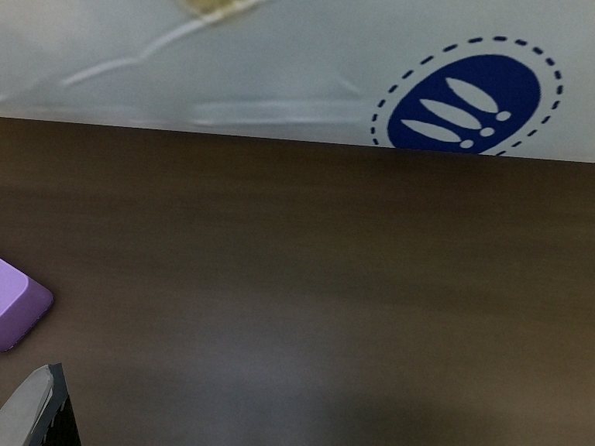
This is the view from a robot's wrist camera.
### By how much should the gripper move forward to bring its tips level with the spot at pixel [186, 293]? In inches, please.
around 6.3 in

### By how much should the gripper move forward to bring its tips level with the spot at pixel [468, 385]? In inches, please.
around 4.3 in

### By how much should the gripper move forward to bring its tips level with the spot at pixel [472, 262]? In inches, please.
around 7.0 in

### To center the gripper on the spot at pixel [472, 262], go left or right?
right

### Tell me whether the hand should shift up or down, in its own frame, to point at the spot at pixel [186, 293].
down

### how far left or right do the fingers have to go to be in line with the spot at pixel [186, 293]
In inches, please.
3.6 in left

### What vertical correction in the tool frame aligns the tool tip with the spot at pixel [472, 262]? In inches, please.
2.6 in down

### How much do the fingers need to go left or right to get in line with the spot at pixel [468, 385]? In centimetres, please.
9.7 cm right

